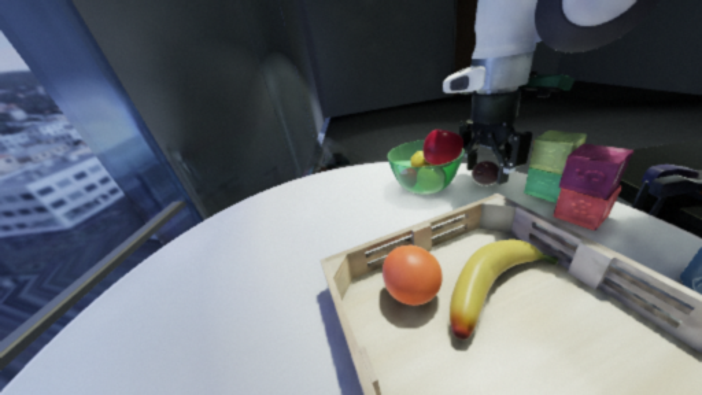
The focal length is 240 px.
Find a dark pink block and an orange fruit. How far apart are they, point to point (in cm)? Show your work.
Dark pink block: at (609, 165), depth ≈ 31.2 cm
Orange fruit: at (413, 283), depth ≈ 26.3 cm
Offset across the image ≈ 30.0 cm
Depth offset = 31.2 − 26.3 = 4.9 cm
Total distance = √(offset across the image² + depth offset²) = √(30.0² + 4.9²) = 30.4 cm
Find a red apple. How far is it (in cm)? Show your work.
Position in the image: (453, 143)
Edge pixels: (423, 143), (460, 152)
Size in the image = √((460 − 423)² + (152 − 143)²) = 38 px
True size ≈ 7.1 cm
Distance from the camera = focal length × true size / size in the image = 240 × 7.1 / 38 = 44.8 cm
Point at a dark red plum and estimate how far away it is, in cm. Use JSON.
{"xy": [488, 177], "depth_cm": 47.4}
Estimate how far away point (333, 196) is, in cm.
57.4
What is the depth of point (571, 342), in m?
0.24
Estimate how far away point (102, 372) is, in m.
0.30
